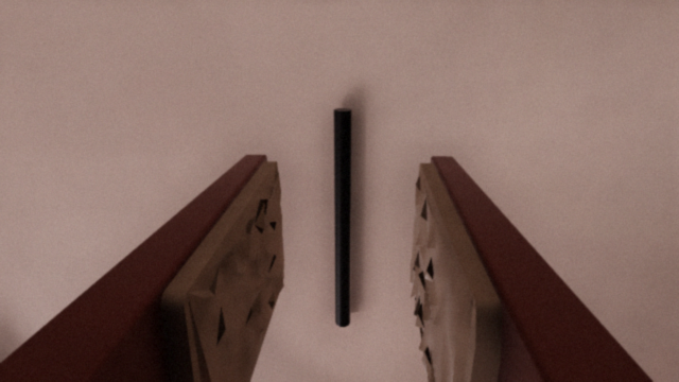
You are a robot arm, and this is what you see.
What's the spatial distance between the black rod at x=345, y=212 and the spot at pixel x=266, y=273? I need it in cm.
4.1 cm
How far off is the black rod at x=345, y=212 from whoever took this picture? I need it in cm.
10.2 cm
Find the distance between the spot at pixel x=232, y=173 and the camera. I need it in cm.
6.2 cm
